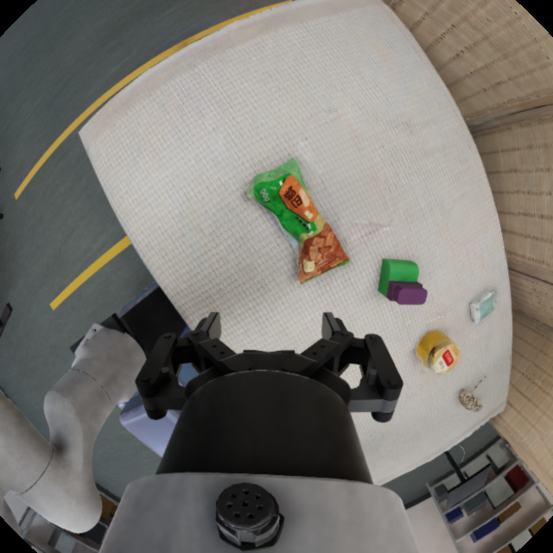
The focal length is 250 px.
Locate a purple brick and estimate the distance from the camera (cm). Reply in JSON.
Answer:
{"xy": [410, 291], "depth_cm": 37.3}

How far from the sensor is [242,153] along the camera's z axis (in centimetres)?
38.3

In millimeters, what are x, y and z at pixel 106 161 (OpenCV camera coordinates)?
(-324, -220, 369)

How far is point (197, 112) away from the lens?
358 mm

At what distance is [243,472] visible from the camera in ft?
0.14

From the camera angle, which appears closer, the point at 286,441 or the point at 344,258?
the point at 286,441

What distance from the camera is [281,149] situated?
383 mm

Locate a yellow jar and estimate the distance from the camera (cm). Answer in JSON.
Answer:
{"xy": [422, 347], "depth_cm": 46.7}

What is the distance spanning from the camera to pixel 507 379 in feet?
1.85

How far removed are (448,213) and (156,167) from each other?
1.841ft

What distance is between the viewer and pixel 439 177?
39.6 centimetres

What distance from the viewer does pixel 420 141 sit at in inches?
14.83

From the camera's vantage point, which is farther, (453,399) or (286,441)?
(453,399)

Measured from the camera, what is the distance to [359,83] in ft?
1.14

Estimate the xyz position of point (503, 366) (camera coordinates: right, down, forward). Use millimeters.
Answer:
(735, 293, 543)

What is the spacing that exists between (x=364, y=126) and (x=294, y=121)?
0.410 ft

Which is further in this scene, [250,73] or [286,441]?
[250,73]

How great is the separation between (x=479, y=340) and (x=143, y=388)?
2.410 feet

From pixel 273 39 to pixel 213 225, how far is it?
377 millimetres
